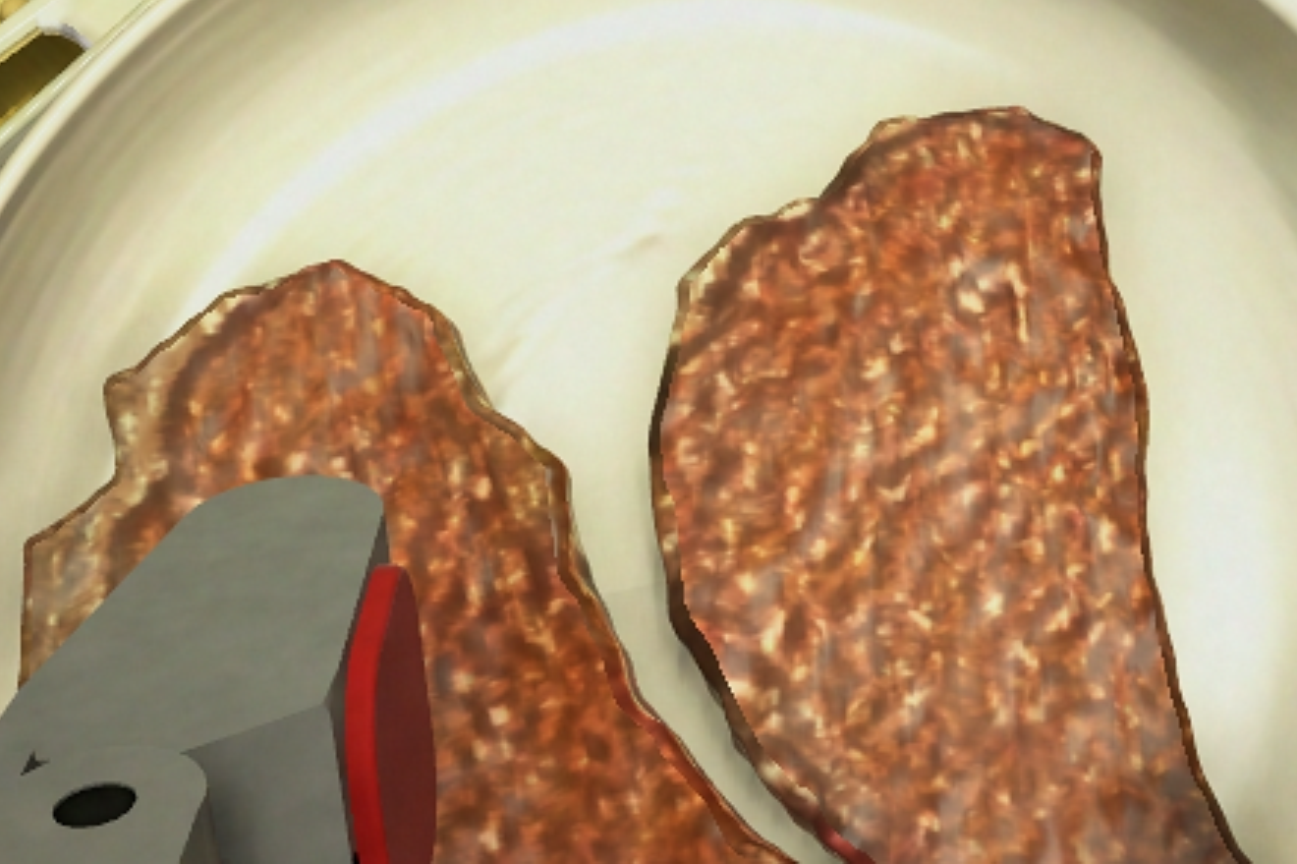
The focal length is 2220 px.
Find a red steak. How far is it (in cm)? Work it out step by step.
Location: (953, 319)
Endpoints: (666, 576), (1146, 474)
Apparent span = √((1146 - 666)² + (576 - 474)²) = 491 px
Actual span ≈ 6.5 cm
Distance = focal length × actual span / apparent span = 2220 × 6.5 / 491 = 29.4 cm
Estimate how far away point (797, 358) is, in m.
0.302
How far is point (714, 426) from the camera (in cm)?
30.0
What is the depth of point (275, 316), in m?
0.305
